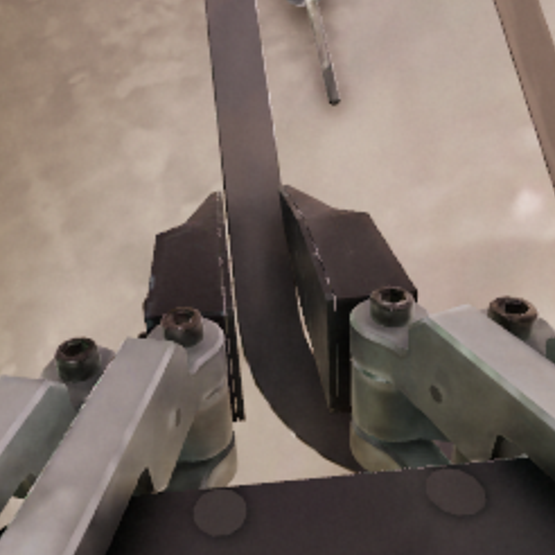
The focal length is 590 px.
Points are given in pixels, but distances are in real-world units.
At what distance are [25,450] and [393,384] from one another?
0.139 feet

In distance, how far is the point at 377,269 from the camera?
90mm

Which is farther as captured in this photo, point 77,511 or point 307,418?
point 307,418

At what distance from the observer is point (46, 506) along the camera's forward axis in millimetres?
46

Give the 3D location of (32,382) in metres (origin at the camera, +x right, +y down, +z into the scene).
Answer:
(-0.025, 0.010, 0.058)

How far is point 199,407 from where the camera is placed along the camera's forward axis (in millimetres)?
75

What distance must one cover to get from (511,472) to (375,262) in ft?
0.134

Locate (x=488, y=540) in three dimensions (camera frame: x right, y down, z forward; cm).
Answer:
(1.6, 2.0, 5.1)

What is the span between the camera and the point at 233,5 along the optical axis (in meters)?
0.147

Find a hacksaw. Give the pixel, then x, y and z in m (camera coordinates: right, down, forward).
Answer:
(242,129), at (-0.009, -0.036, 0.138)

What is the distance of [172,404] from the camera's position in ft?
0.207

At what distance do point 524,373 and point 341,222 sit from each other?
0.168ft

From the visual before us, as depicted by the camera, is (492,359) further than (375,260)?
No

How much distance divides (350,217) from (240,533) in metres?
0.064

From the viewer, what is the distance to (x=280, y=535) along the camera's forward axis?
0.051 metres

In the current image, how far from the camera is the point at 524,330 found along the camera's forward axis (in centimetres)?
7.2

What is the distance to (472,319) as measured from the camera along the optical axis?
0.212ft

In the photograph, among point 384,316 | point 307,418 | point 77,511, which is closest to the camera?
point 77,511
